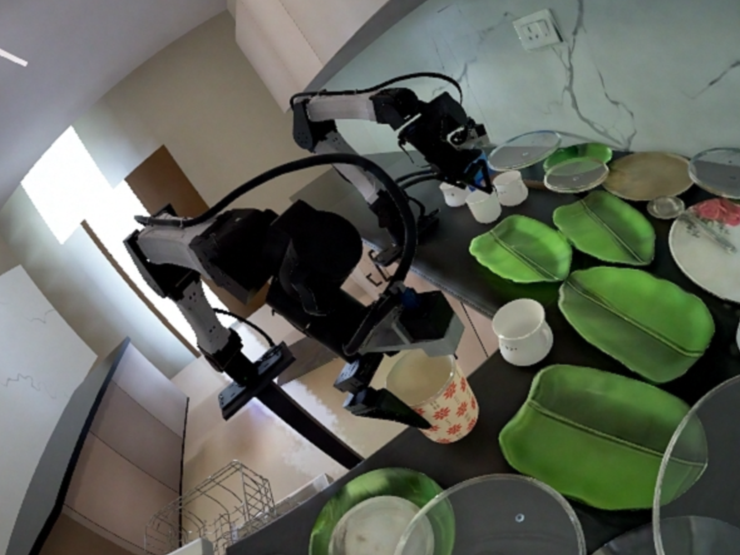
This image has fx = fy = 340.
the white cup at <478, 203> distance from viewpoint ... 70 centimeters
the glass lid at <721, 165> z-depth ... 38 centimeters
the surface at <529, 425> camera distance ... 34 centimeters
the green leaf platter at <651, 346> distance from viewpoint ... 31 centimeters
the surface at <348, 487> depth estimate ... 39 centimeters
farther item, the surface at <513, 439> vs the surface at <513, 199> ... the surface at <513, 199>
the surface at <622, 328> distance from lens ... 36 centimeters
measured distance the surface at <622, 328> to the glass lid at <721, 165> ... 44 centimeters
